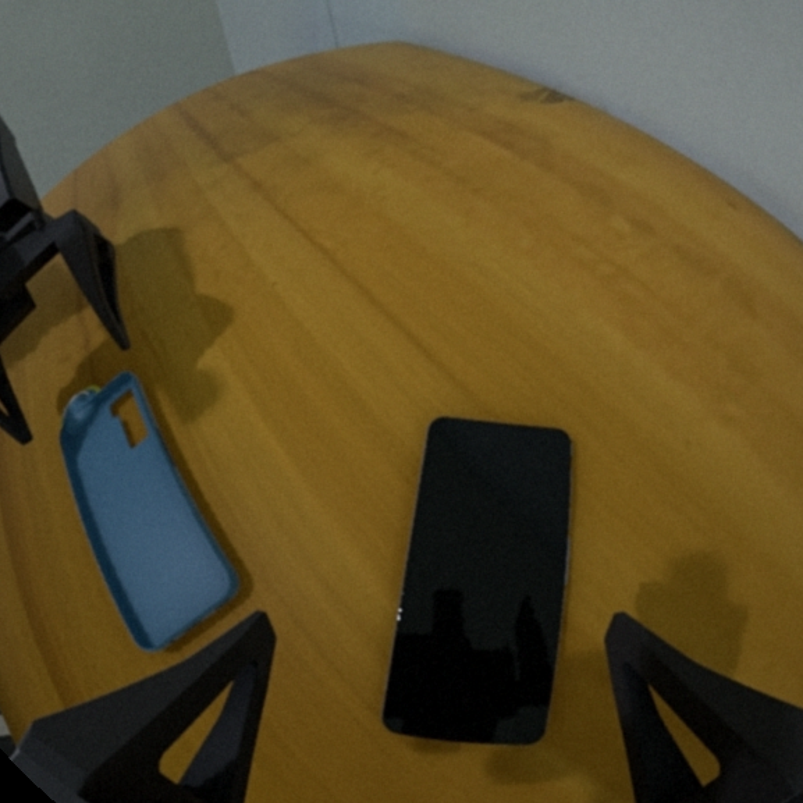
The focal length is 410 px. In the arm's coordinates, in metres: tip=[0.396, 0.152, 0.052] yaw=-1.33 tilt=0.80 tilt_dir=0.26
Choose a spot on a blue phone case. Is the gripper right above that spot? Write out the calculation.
Blue phone case: pixel (160, 579)
Going straight down, the gripper lands at: (443, 616)
Offset right in the image ≈ -0.152 m
Offset up in the image ≈ -0.004 m
Image right, in the arm's axes = (cos(yaw), sin(yaw)) = (cos(-1.33), sin(-1.33)) = (0.238, -0.971)
Image up, in the arm's axes = (-sin(yaw), cos(yaw)) = (0.971, 0.238)
Move = offset right × image right + offset up × image up = -0.152 × (0.238, -0.971) + (-0.004) × (0.971, 0.238) = (-0.040, 0.147) m
New position = tip + move = (0.396, 0.152) + (-0.040, 0.147) = (0.356, 0.299) m
Distance to move = √((-0.040)² + 0.147²) = 0.152 m
Lined up (within 0.02 m)? 0.152 ≥ 0.02, so no
